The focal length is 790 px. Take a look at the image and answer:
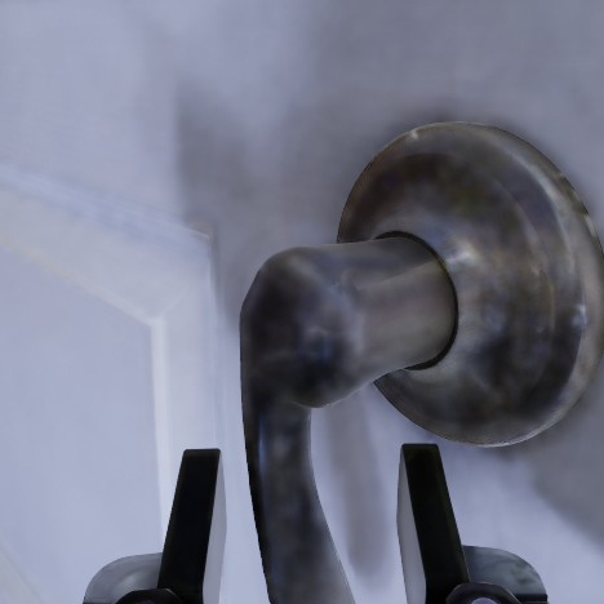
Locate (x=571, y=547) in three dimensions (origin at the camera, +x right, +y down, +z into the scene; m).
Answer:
(0.053, 0.048, 0.155)

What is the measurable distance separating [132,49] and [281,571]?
173 mm

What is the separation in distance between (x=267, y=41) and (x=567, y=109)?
87 millimetres

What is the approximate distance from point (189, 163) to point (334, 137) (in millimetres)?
68

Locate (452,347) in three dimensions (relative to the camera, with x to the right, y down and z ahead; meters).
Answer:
(0.028, 0.009, 0.148)

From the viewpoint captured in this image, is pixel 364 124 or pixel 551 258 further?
pixel 364 124

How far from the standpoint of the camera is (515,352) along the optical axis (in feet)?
0.479

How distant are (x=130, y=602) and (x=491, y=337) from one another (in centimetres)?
7.7

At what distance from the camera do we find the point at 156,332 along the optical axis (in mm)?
283

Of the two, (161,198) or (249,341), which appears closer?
(249,341)

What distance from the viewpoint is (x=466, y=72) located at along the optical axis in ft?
0.502

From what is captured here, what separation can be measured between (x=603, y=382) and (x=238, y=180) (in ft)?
0.382

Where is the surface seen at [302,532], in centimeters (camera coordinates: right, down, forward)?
(0.0, 4.5, 15.4)

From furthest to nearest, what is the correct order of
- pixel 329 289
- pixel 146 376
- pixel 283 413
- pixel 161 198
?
pixel 146 376 → pixel 161 198 → pixel 283 413 → pixel 329 289

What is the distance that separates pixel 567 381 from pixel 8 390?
36.1cm

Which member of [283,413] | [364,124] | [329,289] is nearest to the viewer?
[329,289]

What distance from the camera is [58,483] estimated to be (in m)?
0.398

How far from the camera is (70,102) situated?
297mm

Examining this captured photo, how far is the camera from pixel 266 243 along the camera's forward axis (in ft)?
0.708

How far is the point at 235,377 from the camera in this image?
0.795 ft

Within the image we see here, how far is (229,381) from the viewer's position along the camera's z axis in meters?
0.246

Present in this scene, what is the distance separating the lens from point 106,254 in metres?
0.318

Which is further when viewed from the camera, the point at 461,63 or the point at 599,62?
the point at 461,63
